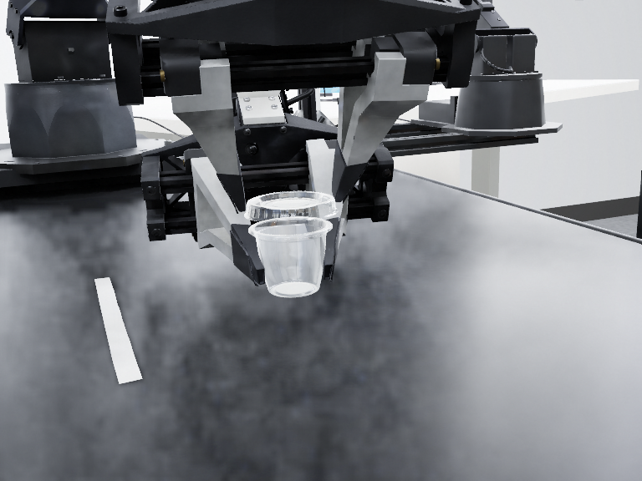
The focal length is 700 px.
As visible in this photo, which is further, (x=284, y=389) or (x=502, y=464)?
(x=284, y=389)

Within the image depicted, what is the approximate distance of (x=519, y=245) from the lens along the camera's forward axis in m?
0.444

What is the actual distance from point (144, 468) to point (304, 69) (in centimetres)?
16.7

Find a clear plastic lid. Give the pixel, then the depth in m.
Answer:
[303, 200], 0.355 m

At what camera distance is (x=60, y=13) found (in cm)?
68.8

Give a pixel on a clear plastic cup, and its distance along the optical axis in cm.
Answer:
(293, 261), 35.1 cm

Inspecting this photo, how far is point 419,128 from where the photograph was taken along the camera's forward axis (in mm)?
1028

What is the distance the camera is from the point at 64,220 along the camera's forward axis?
566 millimetres

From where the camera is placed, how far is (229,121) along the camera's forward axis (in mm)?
298

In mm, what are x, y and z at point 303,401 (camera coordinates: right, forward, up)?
(-6, 253, -58)

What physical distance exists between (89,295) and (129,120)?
1.297 ft

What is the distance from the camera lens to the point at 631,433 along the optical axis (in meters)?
0.224

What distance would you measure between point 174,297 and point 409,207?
25.2 cm

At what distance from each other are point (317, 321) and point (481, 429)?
11.6cm

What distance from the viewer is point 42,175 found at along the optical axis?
26.16 inches

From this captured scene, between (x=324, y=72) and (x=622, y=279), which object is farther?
(x=622, y=279)

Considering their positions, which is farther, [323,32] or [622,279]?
[622,279]

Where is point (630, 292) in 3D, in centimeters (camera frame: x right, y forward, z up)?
(15.6, 35.1, -2.6)

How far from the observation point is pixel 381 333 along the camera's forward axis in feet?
1.023
